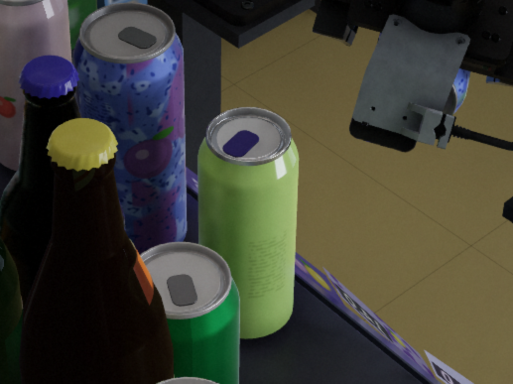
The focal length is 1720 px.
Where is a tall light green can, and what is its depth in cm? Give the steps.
Location: (257, 237)
Edges: (198, 223), (296, 223)
Apparent size = 296 - 198 = 98 px
True size: about 5.7 cm
Distance = focal length * true size / apparent size = 1720 * 5.7 / 98 = 100.0 cm
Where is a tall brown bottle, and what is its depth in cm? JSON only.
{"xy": [86, 254], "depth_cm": 77.8}
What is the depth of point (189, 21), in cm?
135.3
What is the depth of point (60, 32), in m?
1.098
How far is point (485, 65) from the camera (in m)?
1.062
